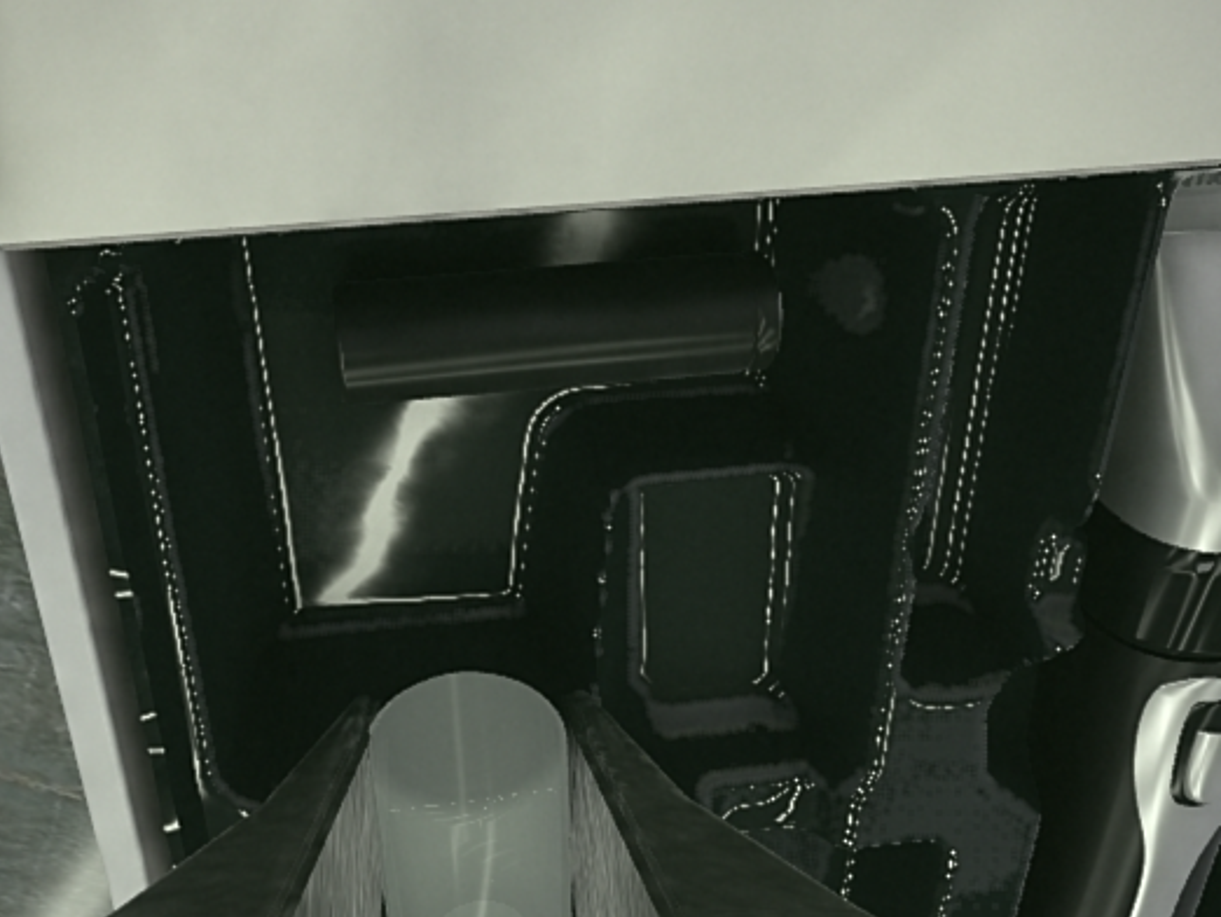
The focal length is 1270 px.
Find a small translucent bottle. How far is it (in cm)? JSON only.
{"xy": [436, 817], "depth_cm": 11.7}
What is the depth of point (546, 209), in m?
0.142
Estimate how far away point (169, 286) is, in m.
0.166
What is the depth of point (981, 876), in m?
0.221
